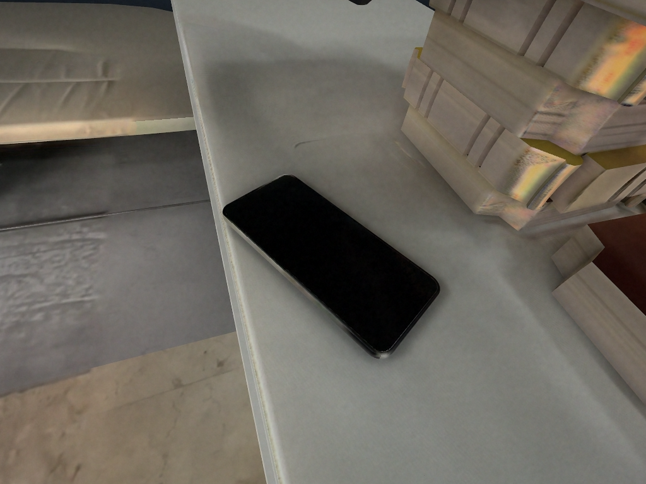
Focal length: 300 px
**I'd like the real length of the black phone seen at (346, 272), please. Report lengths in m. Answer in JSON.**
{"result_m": 0.169}

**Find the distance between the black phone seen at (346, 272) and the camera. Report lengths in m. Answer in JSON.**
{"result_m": 0.218}

